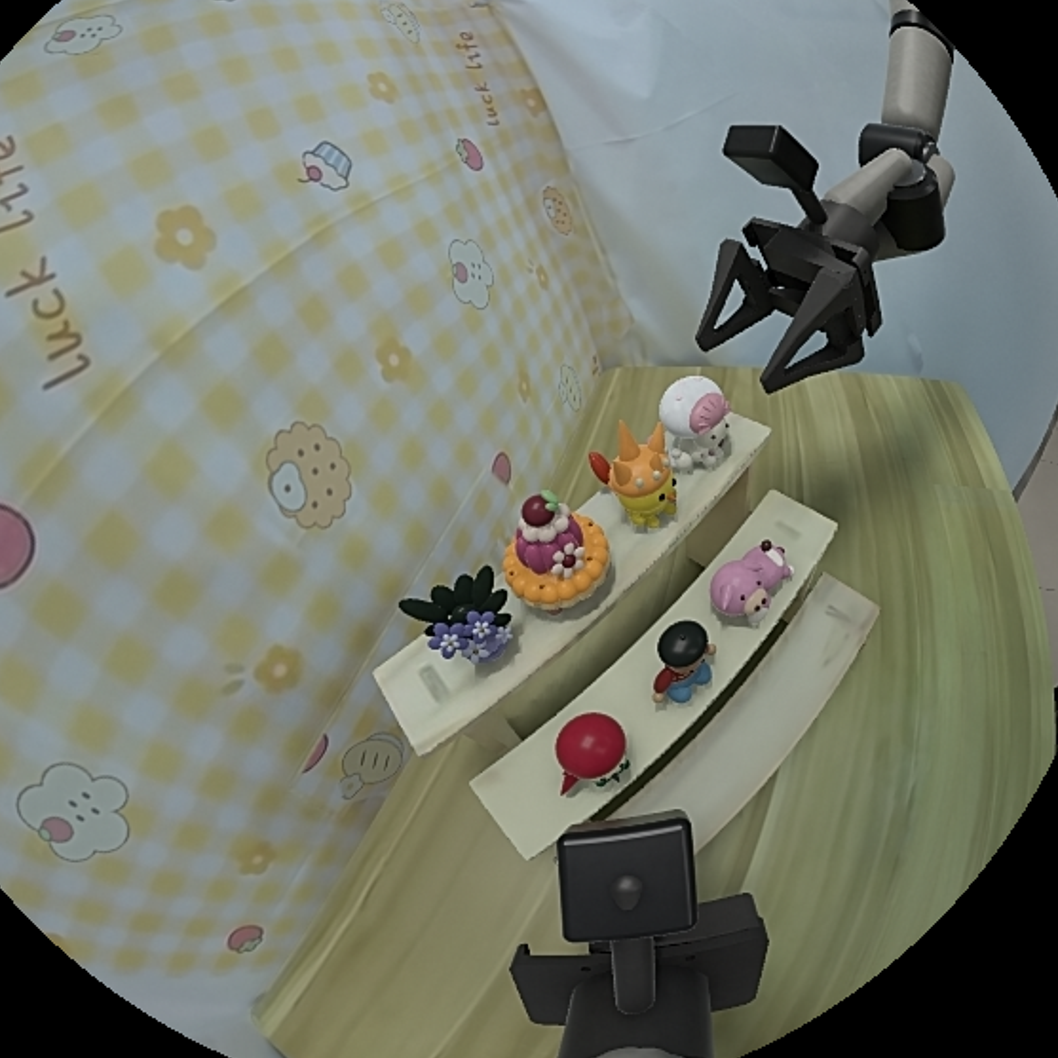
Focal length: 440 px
Q: How distant is the pink animal figurine at (736, 582) from the spiky crowned figurine at (656, 481)?
A: 7.9 cm
Q: gripper aperture needed for the figurine at (572, 551)?
A: 5.0 cm
Q: which one closer to camera, the pink animal figurine at (736, 582) or the red headed figurine at (587, 734)?
A: The red headed figurine
Q: between the white figurine at (694, 422) and the figurine at (572, 551) which is further from camera
A: The white figurine
Q: Looking at this photo, what's the depth of the spiky crowned figurine at (656, 481)?
A: 21.9 cm
